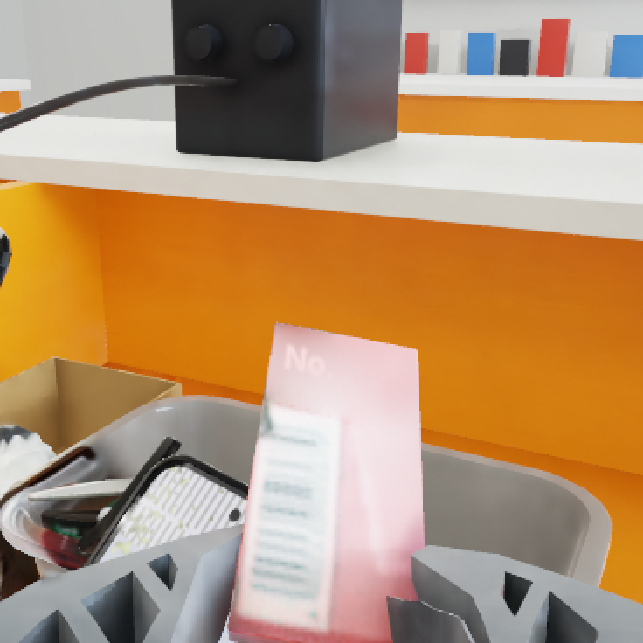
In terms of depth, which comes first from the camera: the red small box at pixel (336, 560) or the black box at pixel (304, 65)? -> the red small box
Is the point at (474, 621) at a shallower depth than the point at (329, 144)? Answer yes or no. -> yes
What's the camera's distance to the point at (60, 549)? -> 0.294 m
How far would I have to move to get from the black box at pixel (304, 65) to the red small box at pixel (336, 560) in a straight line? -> 0.418 m
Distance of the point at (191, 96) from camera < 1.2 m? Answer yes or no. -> yes
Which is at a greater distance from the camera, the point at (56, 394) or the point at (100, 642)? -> the point at (56, 394)
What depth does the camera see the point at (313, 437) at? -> 0.127 m
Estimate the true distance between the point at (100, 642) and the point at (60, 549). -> 0.234 m
